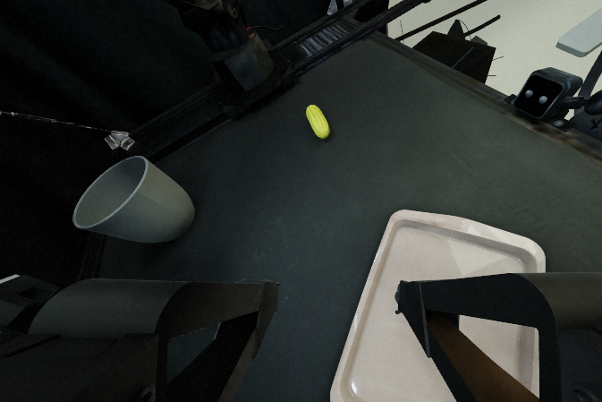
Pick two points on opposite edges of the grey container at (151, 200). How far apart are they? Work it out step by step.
True size ≈ 12.3 cm
Opposite edges: (127, 239), (146, 159)
Size in the image = √((146 - 127)² + (239 - 159)²) = 82 px
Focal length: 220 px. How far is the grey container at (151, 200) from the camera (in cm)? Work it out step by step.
Distance = focal length × true size / size in the image = 220 × 12.3 / 82 = 33.0 cm
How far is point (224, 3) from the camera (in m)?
0.394
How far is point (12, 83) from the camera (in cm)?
46.7
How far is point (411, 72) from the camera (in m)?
0.410
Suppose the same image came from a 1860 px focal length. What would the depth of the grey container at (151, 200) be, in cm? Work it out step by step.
Distance = focal length × true size / size in the image = 1860 × 12.3 / 82 = 279.0 cm
